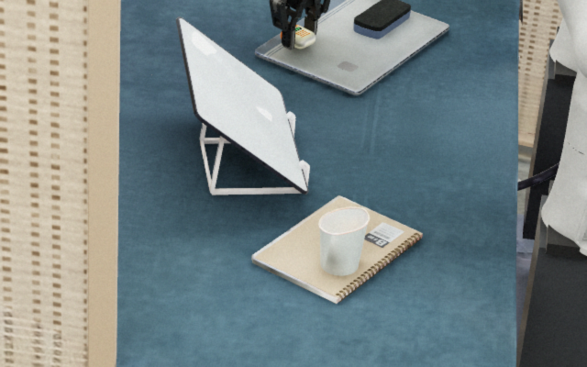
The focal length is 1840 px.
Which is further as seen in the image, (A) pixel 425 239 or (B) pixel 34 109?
(A) pixel 425 239

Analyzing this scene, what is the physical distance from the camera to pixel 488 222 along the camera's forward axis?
272.8 centimetres

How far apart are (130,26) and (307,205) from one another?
602 mm

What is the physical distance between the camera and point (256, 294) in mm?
2547

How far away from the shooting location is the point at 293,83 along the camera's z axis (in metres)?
3.03

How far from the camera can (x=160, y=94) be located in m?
2.98

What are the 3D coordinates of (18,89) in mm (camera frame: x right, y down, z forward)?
(-317, -108, 2125)

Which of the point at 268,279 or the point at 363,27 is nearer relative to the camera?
the point at 268,279

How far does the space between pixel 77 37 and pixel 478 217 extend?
866 millimetres

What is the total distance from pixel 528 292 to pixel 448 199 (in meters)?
0.20

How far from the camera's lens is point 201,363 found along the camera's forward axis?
241.3 centimetres

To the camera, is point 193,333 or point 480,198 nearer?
point 193,333

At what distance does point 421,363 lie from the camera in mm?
2441

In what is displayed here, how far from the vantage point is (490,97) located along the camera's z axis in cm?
303.2

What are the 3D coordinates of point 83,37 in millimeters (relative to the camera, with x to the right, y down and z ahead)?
(-237, -165, 2077)

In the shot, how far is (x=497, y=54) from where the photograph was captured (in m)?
3.16

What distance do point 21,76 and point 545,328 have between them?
1007 millimetres
